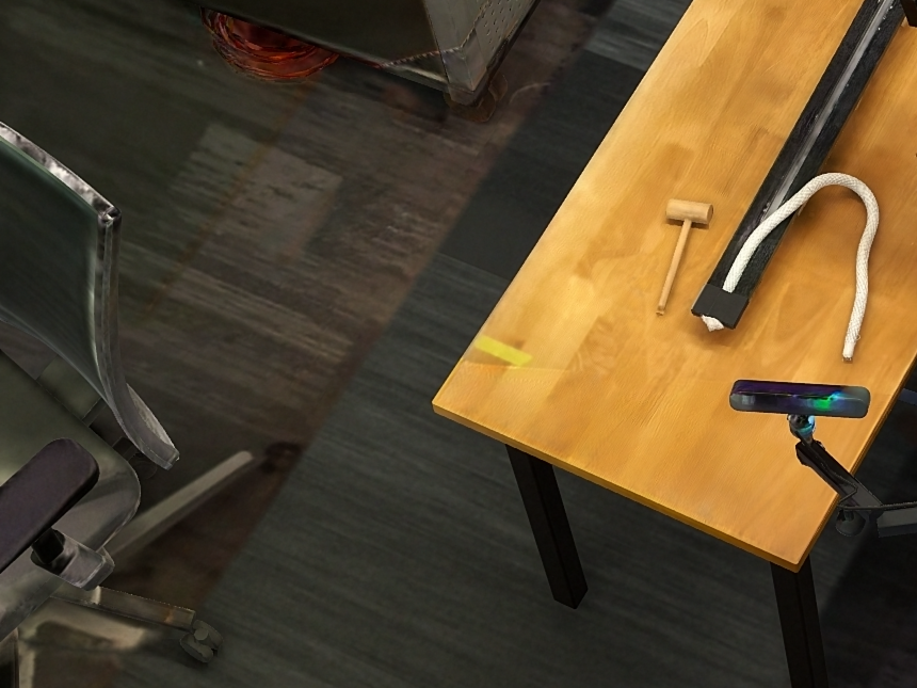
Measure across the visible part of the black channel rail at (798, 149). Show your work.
True size ~ 7.1 cm
Opposite edges: (785, 141), (824, 164)
Size in the image = sqrt((824 - 785)**2 + (164 - 141)**2) = 45 px
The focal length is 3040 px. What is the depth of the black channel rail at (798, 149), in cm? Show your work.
Depth = focal length * true size / size in the image = 3040 * 7.1 / 45 = 479.6 cm
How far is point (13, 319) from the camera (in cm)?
481.5
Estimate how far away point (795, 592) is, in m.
4.462
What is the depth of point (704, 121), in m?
4.621
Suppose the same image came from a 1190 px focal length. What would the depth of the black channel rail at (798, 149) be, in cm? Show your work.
Depth = focal length * true size / size in the image = 1190 * 7.1 / 45 = 187.8 cm
